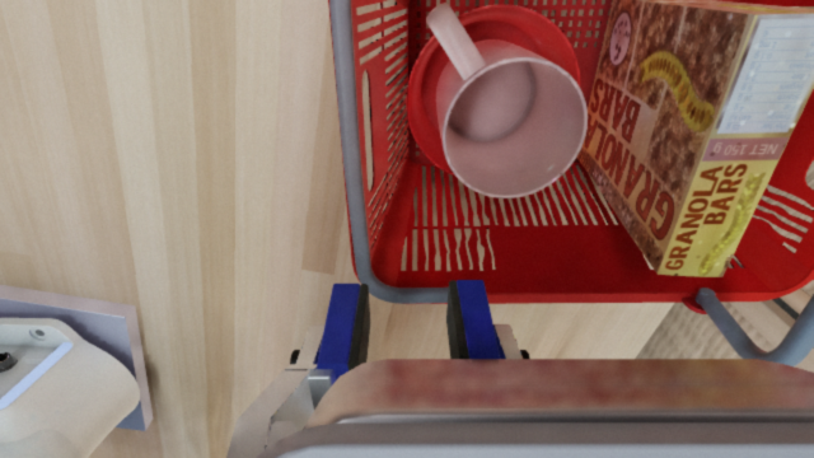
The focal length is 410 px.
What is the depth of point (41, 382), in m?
0.380
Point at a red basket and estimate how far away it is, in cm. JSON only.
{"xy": [537, 255], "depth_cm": 27.5}
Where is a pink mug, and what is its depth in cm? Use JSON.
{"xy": [499, 138], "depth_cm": 32.8}
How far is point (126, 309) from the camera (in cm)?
43.1
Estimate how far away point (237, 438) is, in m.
0.091
